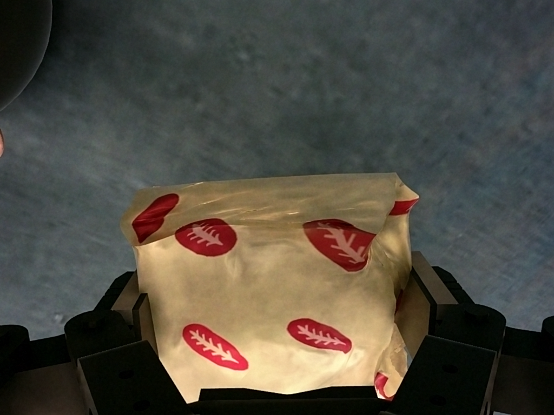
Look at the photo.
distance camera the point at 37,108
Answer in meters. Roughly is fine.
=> About 0.19 meters
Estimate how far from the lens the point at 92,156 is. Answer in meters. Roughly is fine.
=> About 0.21 meters
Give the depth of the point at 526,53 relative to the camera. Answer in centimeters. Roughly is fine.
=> About 20 centimeters
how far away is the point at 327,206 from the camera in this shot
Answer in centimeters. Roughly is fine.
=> About 12 centimeters
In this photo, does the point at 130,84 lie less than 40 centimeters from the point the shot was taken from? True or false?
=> True
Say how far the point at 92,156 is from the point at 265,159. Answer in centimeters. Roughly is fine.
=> About 7 centimeters
